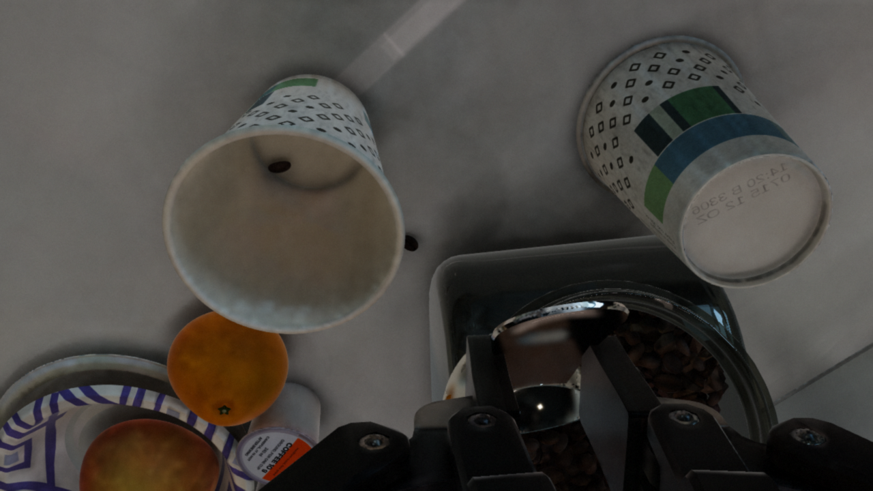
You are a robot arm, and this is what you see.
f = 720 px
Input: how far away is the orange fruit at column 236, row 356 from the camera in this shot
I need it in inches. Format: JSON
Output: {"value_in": 14.9}
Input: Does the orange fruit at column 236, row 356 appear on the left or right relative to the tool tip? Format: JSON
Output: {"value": "left"}
